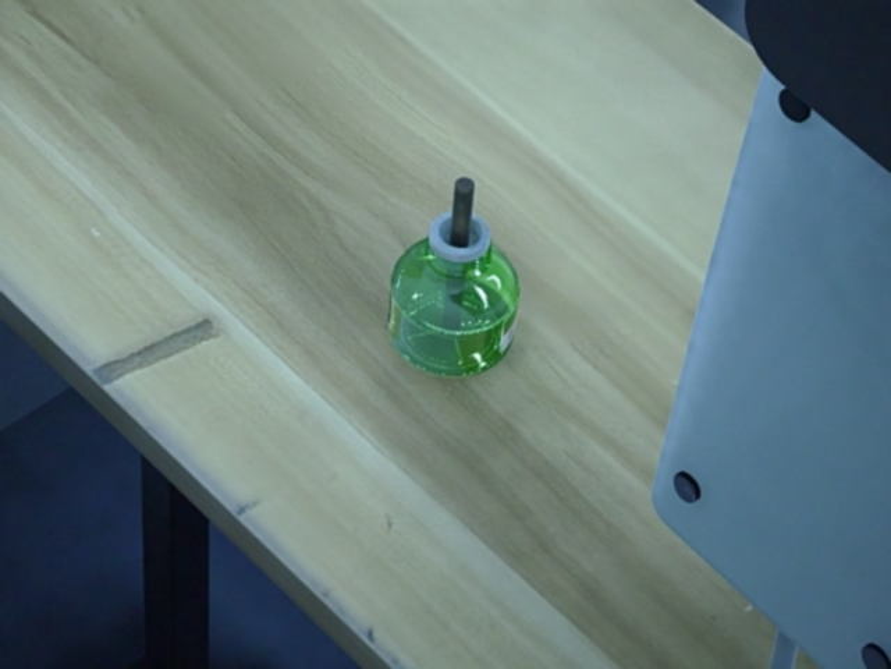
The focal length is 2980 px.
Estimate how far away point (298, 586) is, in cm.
99.2
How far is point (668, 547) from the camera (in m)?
1.01
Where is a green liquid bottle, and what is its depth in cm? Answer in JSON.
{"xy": [471, 312], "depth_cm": 102.7}
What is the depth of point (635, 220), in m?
1.10
